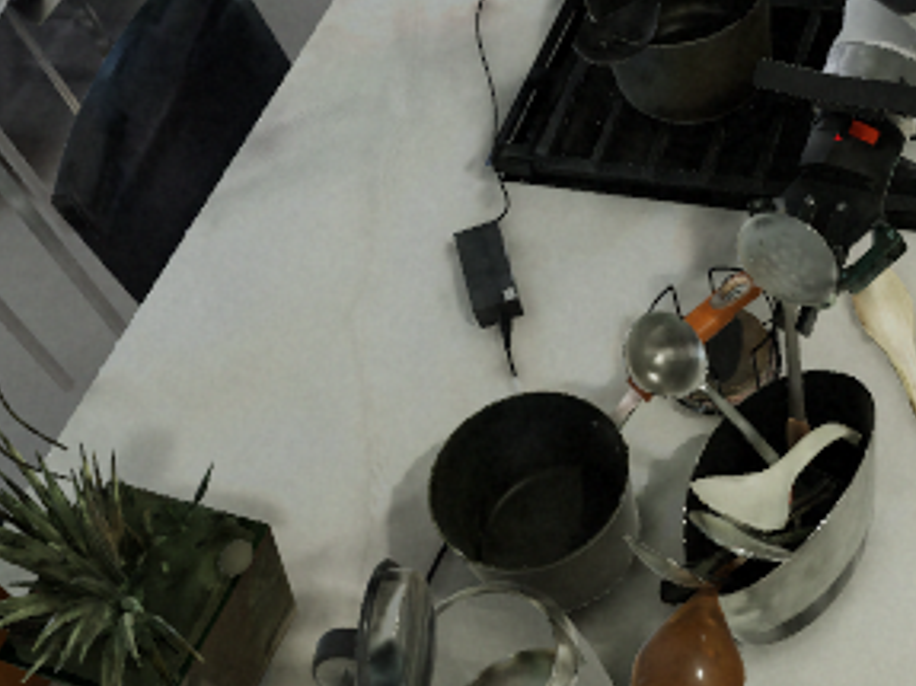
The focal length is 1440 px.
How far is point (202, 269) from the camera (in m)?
1.559
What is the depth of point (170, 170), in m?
1.823
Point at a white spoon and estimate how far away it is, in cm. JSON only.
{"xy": [745, 505], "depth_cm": 112.4}
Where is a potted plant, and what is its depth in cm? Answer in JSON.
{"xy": [205, 601], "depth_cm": 113.2}
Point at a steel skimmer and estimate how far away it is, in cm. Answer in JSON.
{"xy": [789, 260], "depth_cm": 107.4}
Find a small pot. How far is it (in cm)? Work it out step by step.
Position in the image: (518, 483)
Opposite edges: (431, 475), (634, 498)
Apparent size = sqrt((634 - 431)**2 + (498 - 475)**2) = 204 px
Actual size ~ 17.5 cm
Depth = focal length * actual size / apparent size = 1440 * 17.5 / 204 = 123.5 cm
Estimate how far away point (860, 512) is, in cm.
114.2
